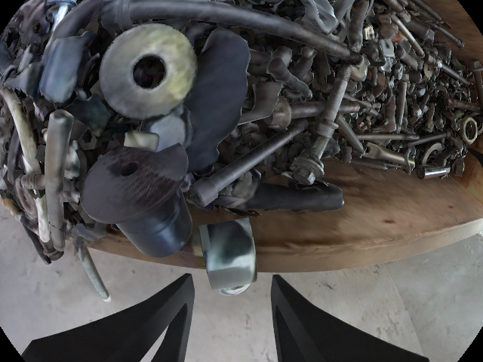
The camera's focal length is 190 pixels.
State the lateral offset of the flanged bolt at column 343, row 78 with respect to the gripper tips.
1) right 7 centimetres 2) left 7 centimetres
1) right 7 centimetres
State the lateral offset of the hex bolt at column 303, row 164 with respect to the gripper tips.
1) right 4 centimetres 2) left 4 centimetres
1) right 4 centimetres
State the lateral offset of the surface at column 429, row 224 with respect to the gripper tips.
1) left 16 centimetres 2) right 16 centimetres
2) right 16 centimetres
State the lateral offset of the surface at column 422, row 202 with respect to the gripper tips.
1) right 18 centimetres 2) left 18 centimetres
1) right 18 centimetres
State the lateral offset of the surface at column 436, row 227 with respect to the gripper tips.
1) left 16 centimetres 2) right 16 centimetres
2) right 16 centimetres
